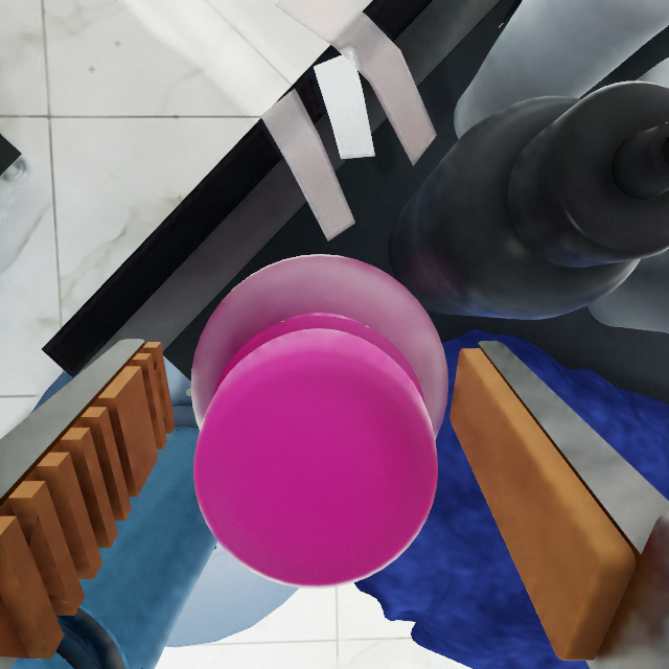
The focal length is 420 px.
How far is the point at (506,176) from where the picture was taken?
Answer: around 96 mm
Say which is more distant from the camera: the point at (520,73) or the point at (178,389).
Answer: the point at (178,389)
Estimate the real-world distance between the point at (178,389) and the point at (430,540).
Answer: around 570 mm
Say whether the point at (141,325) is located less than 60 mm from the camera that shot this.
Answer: no
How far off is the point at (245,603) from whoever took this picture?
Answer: around 696 mm
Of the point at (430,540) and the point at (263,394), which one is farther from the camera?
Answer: the point at (430,540)
